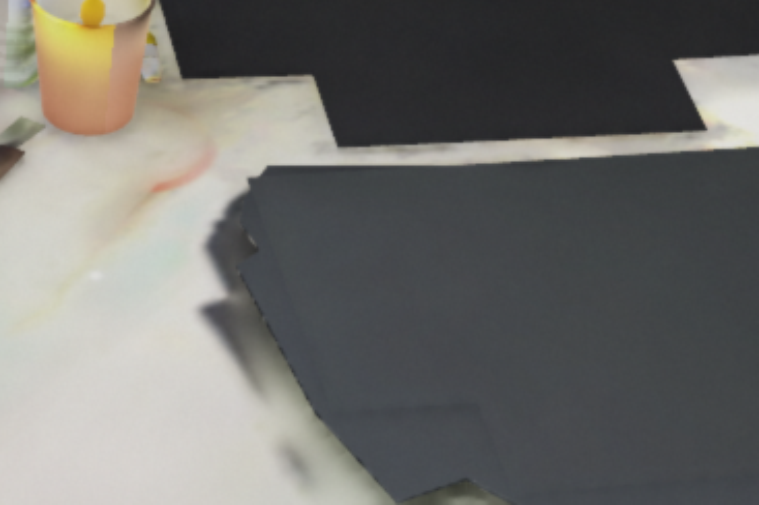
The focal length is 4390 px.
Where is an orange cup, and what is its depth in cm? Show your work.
Location: (77, 56)
Opposite edges: (37, 49), (144, 49)
Apparent span = 144 − 37 = 107 px
Real span ≈ 9.7 cm
Depth = focal length × real span / apparent span = 4390 × 9.7 / 107 = 398.0 cm
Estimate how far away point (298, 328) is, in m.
3.79
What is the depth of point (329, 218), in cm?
394.0
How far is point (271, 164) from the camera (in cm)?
405.0
